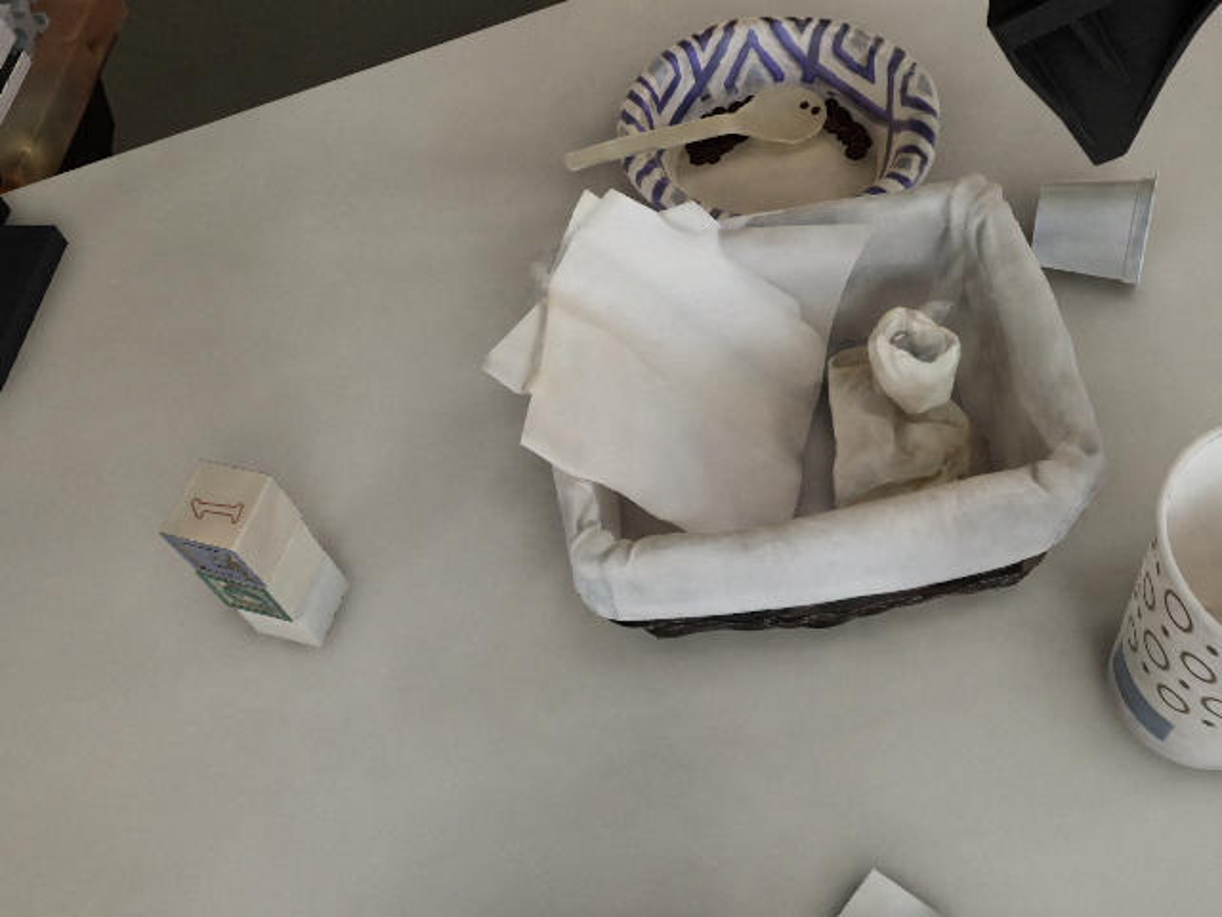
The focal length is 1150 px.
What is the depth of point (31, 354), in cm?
56.5
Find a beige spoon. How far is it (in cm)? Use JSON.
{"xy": [760, 123], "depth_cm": 57.9}
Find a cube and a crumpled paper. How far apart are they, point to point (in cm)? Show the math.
Cube: at (216, 530), depth ≈ 39.0 cm
Crumpled paper: at (879, 407), depth ≈ 44.8 cm
Difference in the image plane ≈ 24.2 cm
Depth difference = 44.8 − 39.0 = 5.8 cm
Straight-line distance = √(difference in the image plane² + depth difference²) = √(24.2² + 5.8²) = 24.9 cm
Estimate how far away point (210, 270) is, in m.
0.581
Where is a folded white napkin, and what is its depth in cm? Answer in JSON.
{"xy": [724, 398], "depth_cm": 45.0}
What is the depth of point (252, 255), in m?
0.584
